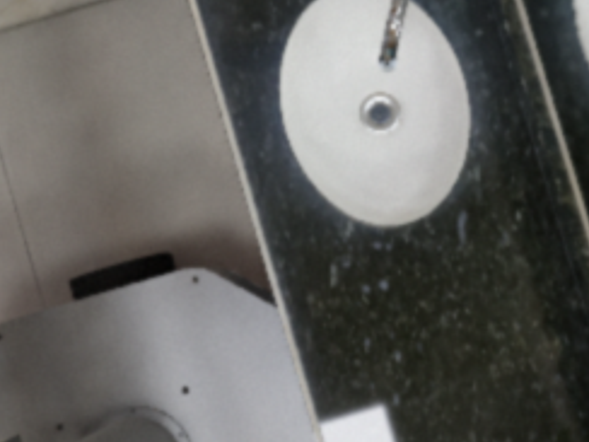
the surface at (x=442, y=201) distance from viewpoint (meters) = 1.75
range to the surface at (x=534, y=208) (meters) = 1.74
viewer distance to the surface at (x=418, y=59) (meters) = 1.87
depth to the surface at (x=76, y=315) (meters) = 2.24
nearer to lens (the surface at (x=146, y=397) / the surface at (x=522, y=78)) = surface at (x=522, y=78)
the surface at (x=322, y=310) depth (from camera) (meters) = 1.76
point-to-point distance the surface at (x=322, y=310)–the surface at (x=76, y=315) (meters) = 0.63
